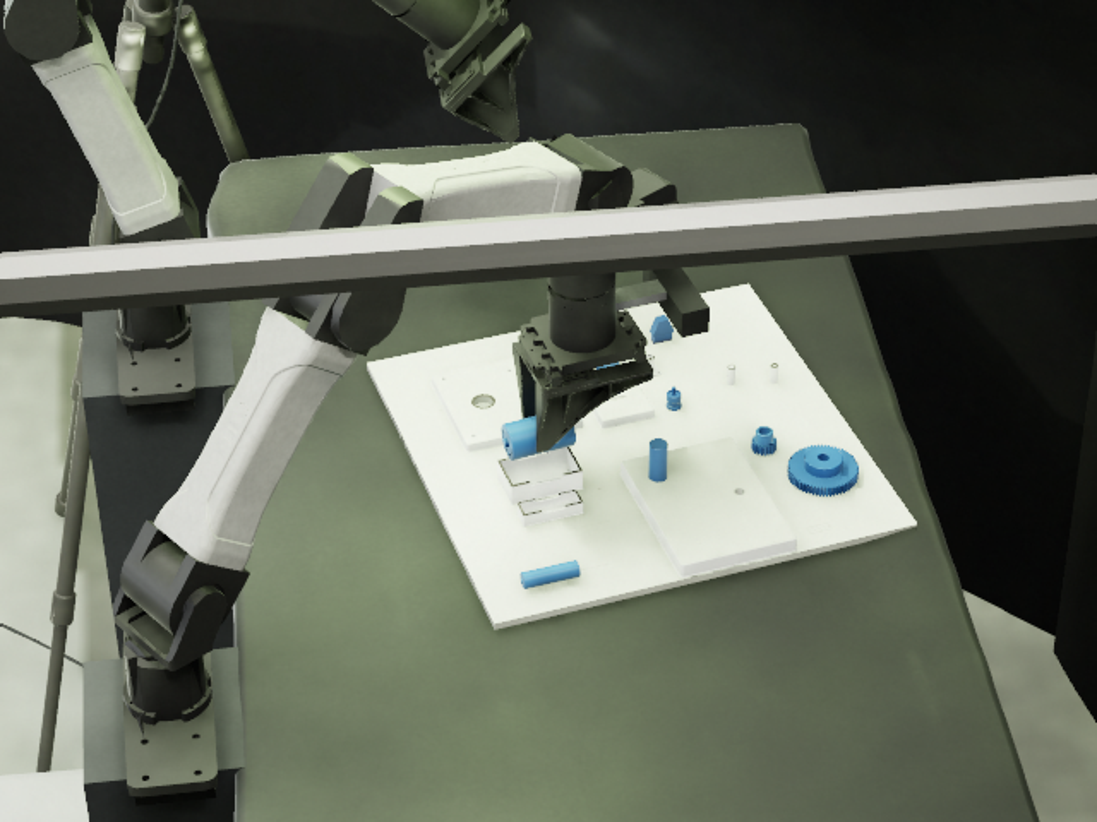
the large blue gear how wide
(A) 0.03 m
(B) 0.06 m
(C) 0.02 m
(B)
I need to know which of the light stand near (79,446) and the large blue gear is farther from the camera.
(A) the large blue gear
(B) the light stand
(B)
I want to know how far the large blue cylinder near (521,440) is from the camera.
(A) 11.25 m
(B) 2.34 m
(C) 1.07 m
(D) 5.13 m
(B)
